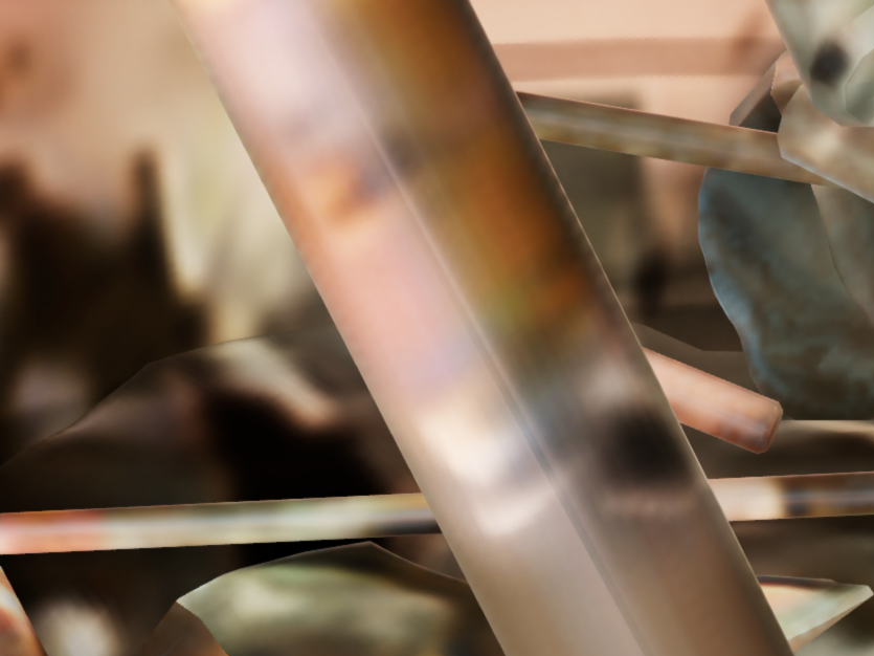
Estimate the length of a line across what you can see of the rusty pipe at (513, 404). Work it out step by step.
Physical span ≈ 3.6 cm
Opposite edges: (405, 460), (638, 340)
Span in pixels = √((638 - 405)² + (460 - 340)²) = 262 px
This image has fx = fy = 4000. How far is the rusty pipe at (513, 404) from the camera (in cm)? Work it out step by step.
Depth = focal length × physical span / span in pixels = 4000 × 3.6 / 262 = 55.0 cm
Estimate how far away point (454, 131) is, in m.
0.531
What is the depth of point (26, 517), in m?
0.699
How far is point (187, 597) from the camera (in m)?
0.698
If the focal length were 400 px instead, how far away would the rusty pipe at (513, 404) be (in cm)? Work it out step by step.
Depth = focal length × physical span / span in pixels = 400 × 3.6 / 262 = 5.5 cm
